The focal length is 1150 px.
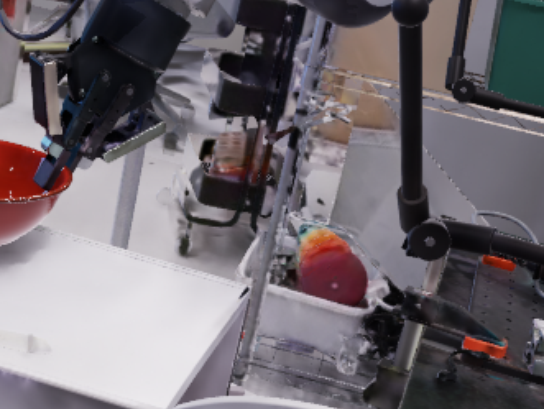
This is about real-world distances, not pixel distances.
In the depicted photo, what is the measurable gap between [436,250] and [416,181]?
0.204 ft

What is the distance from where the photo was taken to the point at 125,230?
1.502m

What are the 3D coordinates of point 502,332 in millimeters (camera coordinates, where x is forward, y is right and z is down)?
(1133, 223, 125)

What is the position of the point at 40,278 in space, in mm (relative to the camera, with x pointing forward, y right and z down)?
(870, -176, 56)

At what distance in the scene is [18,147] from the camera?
95.3 cm

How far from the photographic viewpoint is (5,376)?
719 mm

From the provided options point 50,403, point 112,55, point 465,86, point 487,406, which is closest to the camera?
point 50,403

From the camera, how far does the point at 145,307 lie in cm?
86.0

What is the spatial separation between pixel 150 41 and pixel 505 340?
0.441 m

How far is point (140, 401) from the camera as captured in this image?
71.9 cm

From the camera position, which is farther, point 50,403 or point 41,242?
point 41,242

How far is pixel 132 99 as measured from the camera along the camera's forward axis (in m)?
0.930

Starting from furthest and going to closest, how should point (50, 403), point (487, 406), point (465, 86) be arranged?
point (465, 86)
point (487, 406)
point (50, 403)

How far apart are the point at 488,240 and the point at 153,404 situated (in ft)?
0.934

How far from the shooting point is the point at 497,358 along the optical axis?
106.7 centimetres

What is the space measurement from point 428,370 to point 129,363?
0.359 metres

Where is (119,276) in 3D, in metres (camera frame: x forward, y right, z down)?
(0.905, -0.120, 0.057)

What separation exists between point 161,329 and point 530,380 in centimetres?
39.2

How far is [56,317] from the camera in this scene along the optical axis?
813mm

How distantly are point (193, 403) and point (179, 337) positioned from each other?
14.0 cm

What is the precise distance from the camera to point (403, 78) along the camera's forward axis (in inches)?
29.85

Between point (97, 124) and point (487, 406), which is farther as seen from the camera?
point (487, 406)
